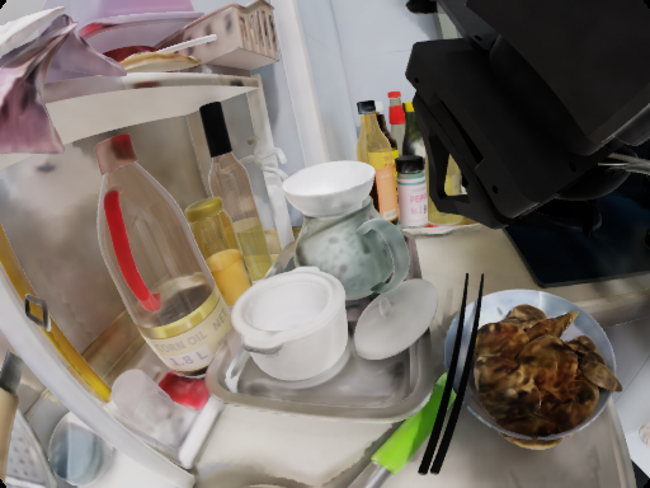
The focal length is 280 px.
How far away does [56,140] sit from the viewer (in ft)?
0.286

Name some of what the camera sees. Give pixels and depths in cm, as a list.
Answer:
- white ceramic pot (300, 346): 21.5 cm
- large clear bottle (159, 228): 21.5 cm
- rack (52, 101): 9.1 cm
- mottled ceramic vessel (377, 249): 30.6 cm
- small white bowl (326, 189): 37.2 cm

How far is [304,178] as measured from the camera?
36.4cm

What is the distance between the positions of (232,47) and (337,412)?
342 millimetres

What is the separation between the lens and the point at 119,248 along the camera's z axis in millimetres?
189

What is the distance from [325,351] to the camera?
0.759ft

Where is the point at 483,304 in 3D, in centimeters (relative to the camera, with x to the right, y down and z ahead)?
(16.9, 6.5, 25.8)

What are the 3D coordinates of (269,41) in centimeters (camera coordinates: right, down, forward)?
(-7.0, -25.7, 28.1)

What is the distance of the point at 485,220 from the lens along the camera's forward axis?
9.6 centimetres

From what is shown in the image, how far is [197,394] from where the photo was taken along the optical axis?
22.8 cm

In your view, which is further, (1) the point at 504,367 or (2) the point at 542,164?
(1) the point at 504,367

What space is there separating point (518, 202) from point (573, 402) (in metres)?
0.197

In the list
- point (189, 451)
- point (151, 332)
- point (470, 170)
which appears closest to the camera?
point (470, 170)

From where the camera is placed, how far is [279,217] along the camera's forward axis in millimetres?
459

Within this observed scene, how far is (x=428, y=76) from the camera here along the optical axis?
0.237 feet

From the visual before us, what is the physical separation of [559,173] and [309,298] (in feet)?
0.900

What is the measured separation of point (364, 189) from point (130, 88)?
0.803 feet

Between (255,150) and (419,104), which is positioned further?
(255,150)
